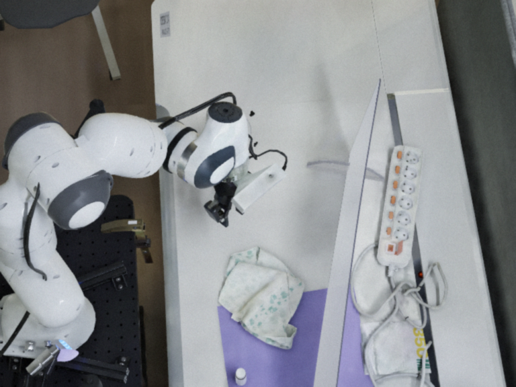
width of the white power strip at pixel x=395, y=242? Answer in a sentence. -> The width across the white power strip at pixel x=395, y=242 works out to 0.08 m.
Find the distance between the divider screen at pixel x=341, y=256 and the white power strip at pixel x=395, y=242. Answer in a sentence. -> Going straight from the divider screen at pixel x=341, y=256 to the white power strip at pixel x=395, y=242 covers 0.24 m.
teleop here, will the cloth fit between the pads at 0.3 m open? -> yes
